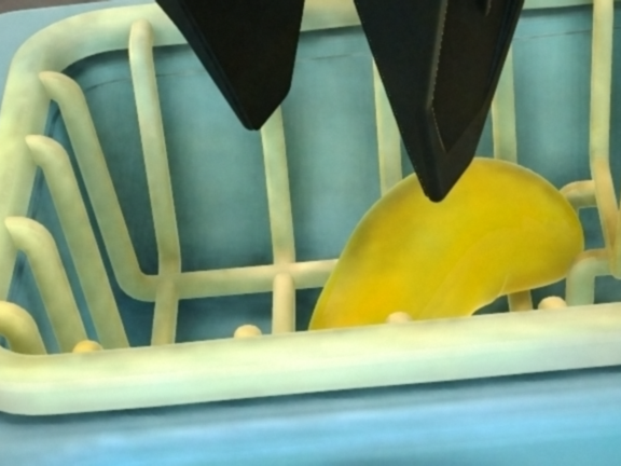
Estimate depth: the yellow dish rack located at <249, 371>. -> It's about 30.5 cm away.
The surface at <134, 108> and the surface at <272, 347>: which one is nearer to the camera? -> The surface at <272, 347>, by the look of it.
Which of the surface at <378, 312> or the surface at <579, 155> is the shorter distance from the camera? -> That would be the surface at <378, 312>.
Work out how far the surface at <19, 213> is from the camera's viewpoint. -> About 35.5 cm from the camera.
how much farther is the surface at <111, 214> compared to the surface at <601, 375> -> About 10.4 cm.
